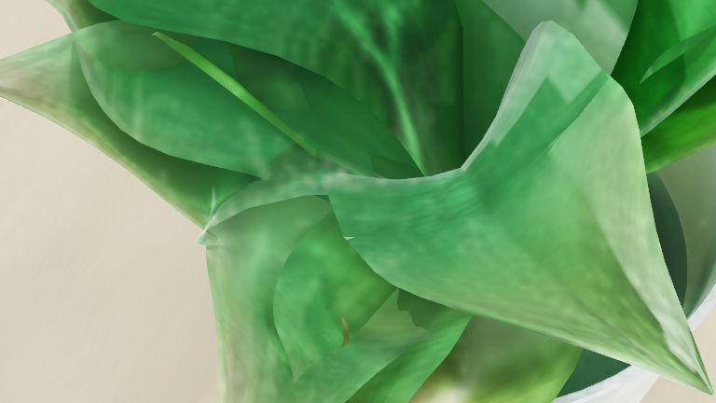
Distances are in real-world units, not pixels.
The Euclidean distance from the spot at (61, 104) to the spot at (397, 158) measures 0.075 m.
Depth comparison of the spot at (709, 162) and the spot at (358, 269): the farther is the spot at (709, 162).
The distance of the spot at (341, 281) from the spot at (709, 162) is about 0.096 m.
